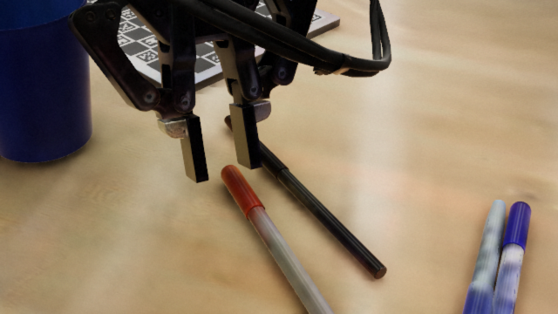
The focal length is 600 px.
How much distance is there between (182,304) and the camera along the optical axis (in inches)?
11.68

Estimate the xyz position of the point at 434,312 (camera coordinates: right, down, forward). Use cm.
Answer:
(7.7, 7.7, 29.9)

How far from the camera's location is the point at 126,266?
1.036ft

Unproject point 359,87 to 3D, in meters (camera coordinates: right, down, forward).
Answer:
(0.064, -0.055, 0.479)

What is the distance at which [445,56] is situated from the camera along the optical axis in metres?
0.53

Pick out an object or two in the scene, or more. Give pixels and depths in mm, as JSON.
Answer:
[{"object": "black pen", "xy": [337, 227], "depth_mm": 334}, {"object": "red-capped pen", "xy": [309, 294], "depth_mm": 292}]

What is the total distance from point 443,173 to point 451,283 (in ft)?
0.32

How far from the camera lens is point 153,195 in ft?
1.19

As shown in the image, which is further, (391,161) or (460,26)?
(460,26)

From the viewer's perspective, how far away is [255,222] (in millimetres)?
335

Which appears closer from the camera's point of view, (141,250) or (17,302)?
(17,302)

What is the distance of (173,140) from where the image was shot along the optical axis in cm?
41.0

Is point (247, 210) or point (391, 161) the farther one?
point (391, 161)

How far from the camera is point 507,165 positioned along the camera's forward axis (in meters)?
0.40

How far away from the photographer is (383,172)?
390mm

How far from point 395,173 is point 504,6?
1.087 feet

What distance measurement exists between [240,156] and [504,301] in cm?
16.2

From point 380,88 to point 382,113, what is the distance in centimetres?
3.8
